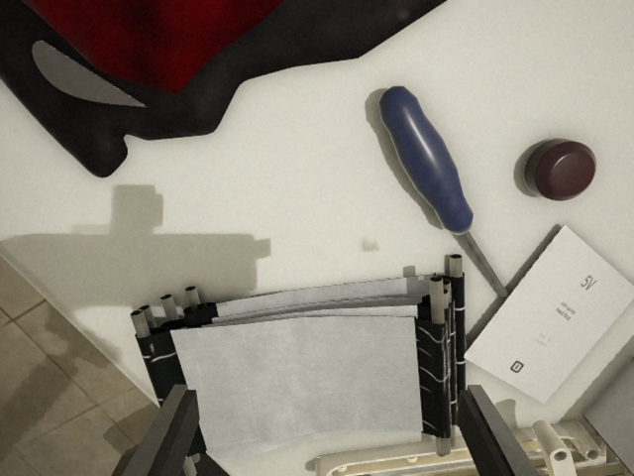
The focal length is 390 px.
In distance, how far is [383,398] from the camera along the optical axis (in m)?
0.352

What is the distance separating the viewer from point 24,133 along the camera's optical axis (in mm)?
297

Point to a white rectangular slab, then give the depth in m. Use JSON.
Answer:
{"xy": [563, 321], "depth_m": 0.341}

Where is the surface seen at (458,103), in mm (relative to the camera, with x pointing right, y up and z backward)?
(105, 99, -290)

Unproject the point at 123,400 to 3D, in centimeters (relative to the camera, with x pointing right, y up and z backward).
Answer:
(-66.6, -55.7, -134.7)

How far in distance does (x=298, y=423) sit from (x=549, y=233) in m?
0.277

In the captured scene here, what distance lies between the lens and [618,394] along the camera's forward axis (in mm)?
363

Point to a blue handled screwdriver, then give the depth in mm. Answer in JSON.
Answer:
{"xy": [410, 146], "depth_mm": 270}

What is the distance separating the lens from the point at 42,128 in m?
0.296

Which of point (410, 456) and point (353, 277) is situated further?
point (410, 456)

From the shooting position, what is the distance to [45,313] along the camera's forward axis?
4.044ft

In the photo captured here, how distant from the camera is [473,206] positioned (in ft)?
1.039

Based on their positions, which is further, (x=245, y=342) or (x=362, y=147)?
(x=245, y=342)

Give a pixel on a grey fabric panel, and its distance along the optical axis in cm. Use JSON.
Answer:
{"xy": [299, 380], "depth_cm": 34.7}

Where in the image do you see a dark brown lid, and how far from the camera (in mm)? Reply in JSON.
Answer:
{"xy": [549, 164], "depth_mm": 280}

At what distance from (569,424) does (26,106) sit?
0.546 meters

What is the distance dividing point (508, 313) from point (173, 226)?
0.961 feet

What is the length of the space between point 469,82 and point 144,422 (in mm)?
1517

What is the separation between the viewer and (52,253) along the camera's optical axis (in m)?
0.330

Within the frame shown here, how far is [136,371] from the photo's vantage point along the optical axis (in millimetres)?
370

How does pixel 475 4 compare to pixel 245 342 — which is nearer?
pixel 475 4
